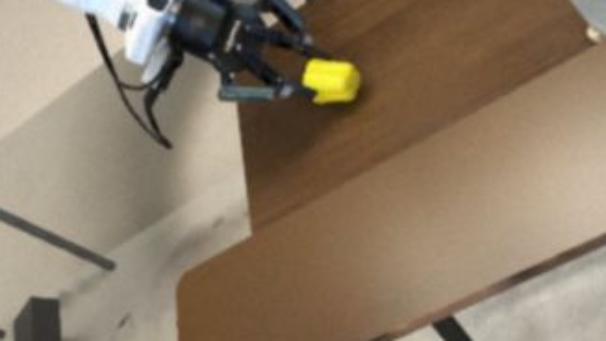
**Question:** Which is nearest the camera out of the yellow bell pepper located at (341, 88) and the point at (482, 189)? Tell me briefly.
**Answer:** The point at (482, 189), I think.

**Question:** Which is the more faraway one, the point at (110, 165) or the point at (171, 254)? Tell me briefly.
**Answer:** The farther one is the point at (110, 165).

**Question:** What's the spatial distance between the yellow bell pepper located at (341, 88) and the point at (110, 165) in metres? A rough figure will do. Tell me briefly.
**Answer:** 1.73m or so.

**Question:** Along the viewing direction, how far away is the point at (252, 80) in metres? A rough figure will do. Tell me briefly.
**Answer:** Depth: 1.14m.

